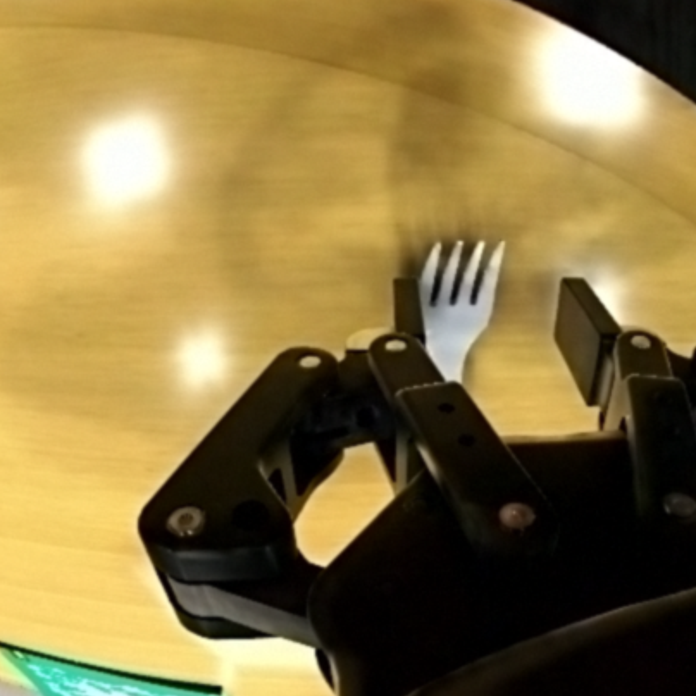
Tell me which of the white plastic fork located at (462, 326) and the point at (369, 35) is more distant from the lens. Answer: The white plastic fork located at (462, 326).
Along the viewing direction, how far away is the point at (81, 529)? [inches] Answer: 10.9 in.
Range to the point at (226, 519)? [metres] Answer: 0.083 m.
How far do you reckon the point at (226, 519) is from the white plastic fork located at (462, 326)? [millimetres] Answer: 115 mm.
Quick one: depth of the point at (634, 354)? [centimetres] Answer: 11.7 cm.
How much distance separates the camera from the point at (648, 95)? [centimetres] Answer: 12.8 cm.
